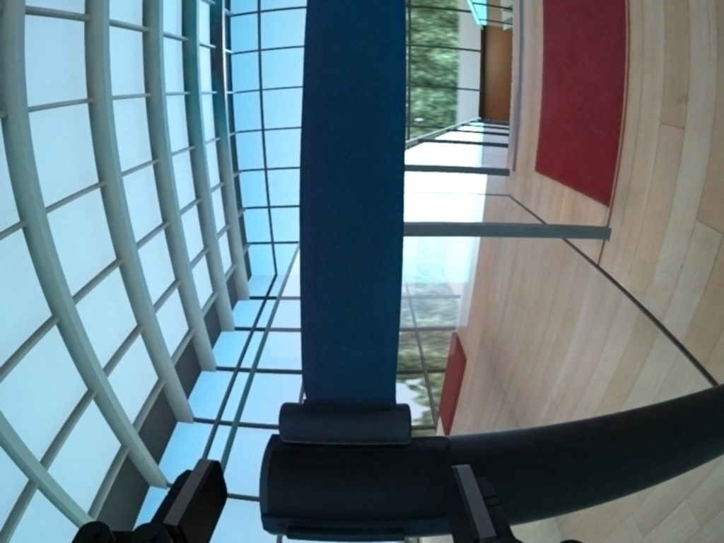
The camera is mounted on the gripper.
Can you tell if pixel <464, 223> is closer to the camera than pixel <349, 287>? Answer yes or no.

No

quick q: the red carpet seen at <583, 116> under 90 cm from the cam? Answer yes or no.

No

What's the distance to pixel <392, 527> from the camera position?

15.3 cm

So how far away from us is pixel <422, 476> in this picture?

16.5 cm

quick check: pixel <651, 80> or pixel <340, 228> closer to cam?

Pixel <340, 228>

